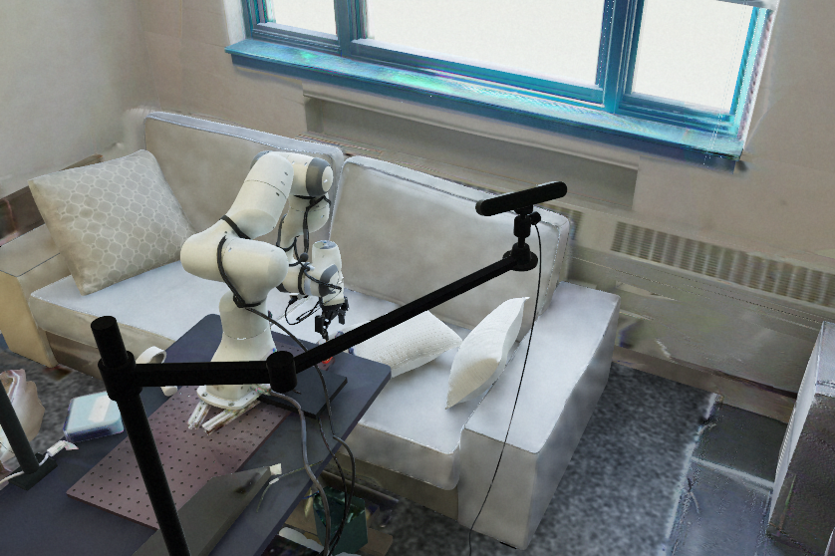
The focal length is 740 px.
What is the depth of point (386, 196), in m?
2.78
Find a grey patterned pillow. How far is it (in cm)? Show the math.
Location: (90, 234)
Endpoints: (96, 163), (138, 274)
Span in pixels = √((138 − 96)² + (274 − 163)²) = 119 px
True span ≈ 46.2 cm
Depth = focal length × true span ÷ span in pixels = 740 × 46.2 ÷ 119 = 287.3 cm
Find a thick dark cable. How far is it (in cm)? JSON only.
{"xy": [327, 543], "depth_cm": 177.6}
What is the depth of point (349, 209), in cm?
282.8
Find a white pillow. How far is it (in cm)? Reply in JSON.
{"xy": [480, 350], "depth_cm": 228.0}
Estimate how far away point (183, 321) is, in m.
2.62
